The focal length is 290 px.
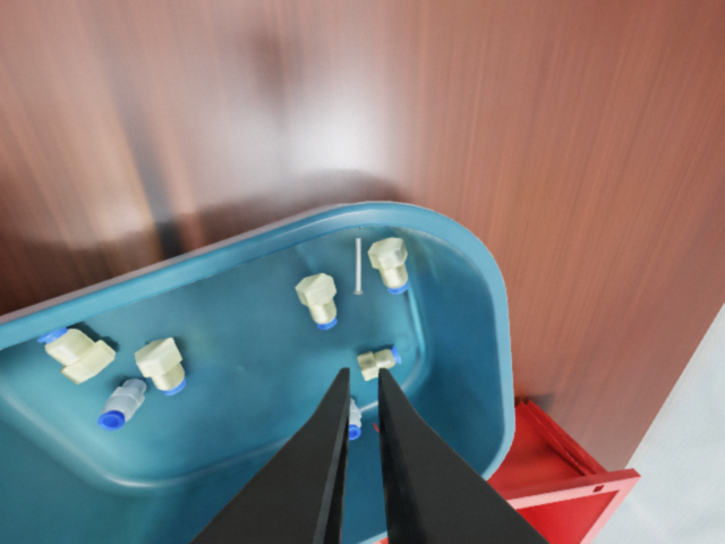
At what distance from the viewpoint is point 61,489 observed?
0.512 feet

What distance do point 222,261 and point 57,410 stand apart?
0.167 meters

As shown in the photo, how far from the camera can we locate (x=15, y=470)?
141 millimetres

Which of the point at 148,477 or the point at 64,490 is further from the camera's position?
the point at 148,477

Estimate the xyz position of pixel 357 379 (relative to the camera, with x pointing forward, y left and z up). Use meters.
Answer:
(0.184, 0.003, -0.069)

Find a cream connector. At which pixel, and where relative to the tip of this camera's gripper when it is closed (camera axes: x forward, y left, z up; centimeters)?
(312, 295), offset (2.8, 2.4, 3.0)

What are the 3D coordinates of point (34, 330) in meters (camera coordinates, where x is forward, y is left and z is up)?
(0.071, 0.081, -0.014)

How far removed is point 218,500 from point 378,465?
102 mm

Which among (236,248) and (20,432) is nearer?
(236,248)

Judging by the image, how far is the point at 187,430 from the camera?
0.572 ft

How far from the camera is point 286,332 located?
0.160 meters

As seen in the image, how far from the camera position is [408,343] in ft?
0.593

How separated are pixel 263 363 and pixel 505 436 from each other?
12.8 centimetres

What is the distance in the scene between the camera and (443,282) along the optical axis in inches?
4.93

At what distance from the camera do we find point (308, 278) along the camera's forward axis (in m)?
0.147

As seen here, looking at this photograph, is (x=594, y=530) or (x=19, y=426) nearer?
(x=19, y=426)

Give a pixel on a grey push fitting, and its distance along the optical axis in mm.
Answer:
[120,405], 137 mm

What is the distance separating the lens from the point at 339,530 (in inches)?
2.99

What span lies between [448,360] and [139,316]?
159 millimetres
